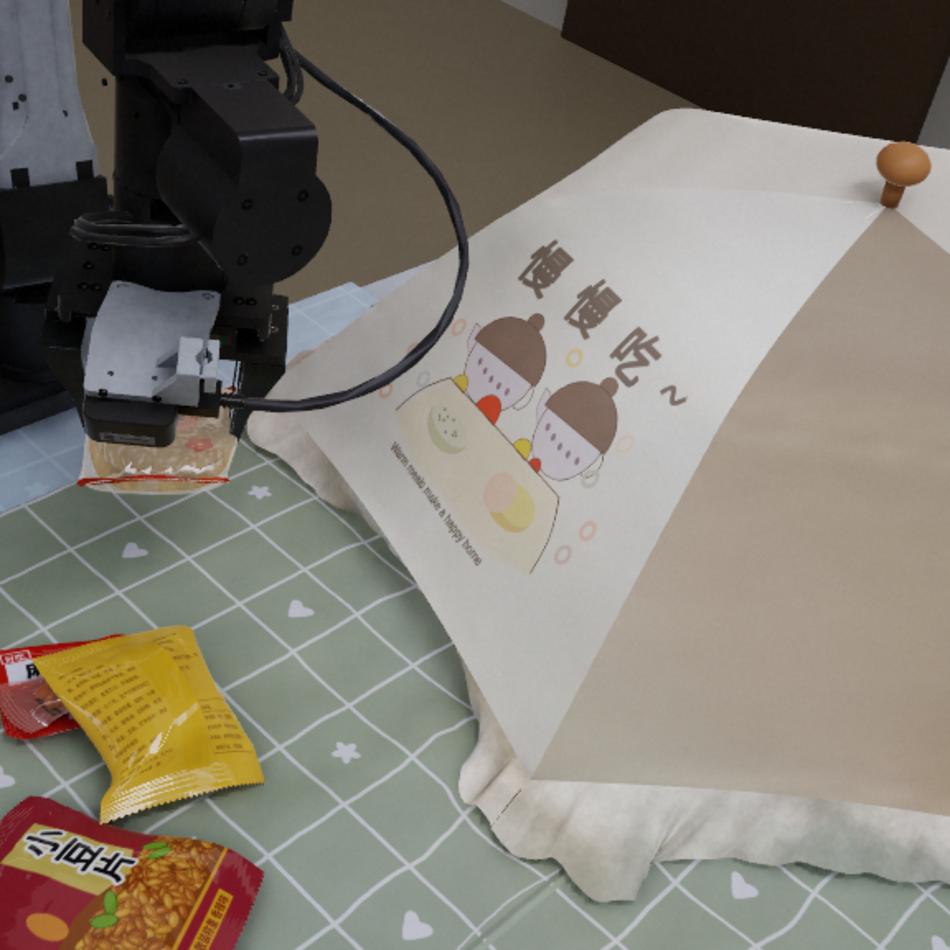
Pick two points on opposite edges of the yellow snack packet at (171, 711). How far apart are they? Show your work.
True span ≈ 6.8 cm
Endpoints: (94, 744), (219, 691)
Span in pixels = √((219 - 94)² + (744 - 691)²) = 136 px
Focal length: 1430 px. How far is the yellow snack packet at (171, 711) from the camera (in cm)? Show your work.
Depth = focal length · true span / span in pixels = 1430 · 6.8 / 136 = 71.5 cm
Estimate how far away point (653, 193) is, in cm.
84.8
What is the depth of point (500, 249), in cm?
86.4
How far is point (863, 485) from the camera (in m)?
0.73
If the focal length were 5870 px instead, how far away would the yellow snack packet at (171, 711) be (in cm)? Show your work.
Depth = focal length · true span / span in pixels = 5870 · 6.8 / 136 = 293.5 cm
